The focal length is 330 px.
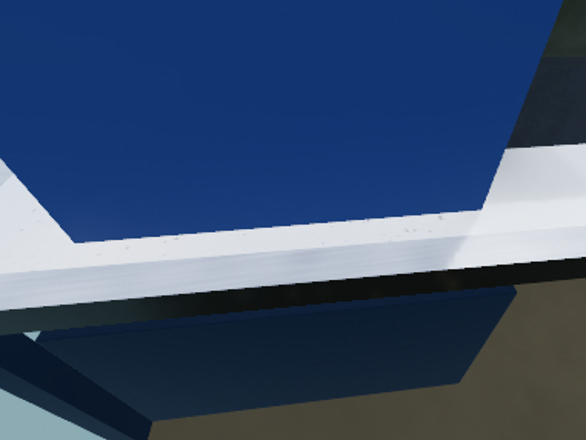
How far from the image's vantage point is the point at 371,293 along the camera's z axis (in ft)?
0.783

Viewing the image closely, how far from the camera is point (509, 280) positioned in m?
0.227

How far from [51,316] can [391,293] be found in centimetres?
23.3

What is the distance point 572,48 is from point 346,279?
1.036 feet

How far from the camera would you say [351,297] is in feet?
0.797

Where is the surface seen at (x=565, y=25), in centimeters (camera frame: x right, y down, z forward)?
(24.1, -17.0, 23.9)

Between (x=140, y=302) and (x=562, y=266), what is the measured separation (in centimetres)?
30.5

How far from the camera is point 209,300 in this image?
0.244m

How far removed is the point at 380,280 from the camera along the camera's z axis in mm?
227

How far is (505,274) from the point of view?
8.73 inches

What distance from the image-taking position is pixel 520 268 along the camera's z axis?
0.216m

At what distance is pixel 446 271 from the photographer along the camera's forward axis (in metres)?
0.219

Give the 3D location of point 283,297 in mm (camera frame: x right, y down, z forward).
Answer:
(-1, 56, 242)

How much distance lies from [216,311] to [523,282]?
0.237 metres

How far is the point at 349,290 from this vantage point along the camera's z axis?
0.773 ft

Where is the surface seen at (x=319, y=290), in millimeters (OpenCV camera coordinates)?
(24, 51, 236)
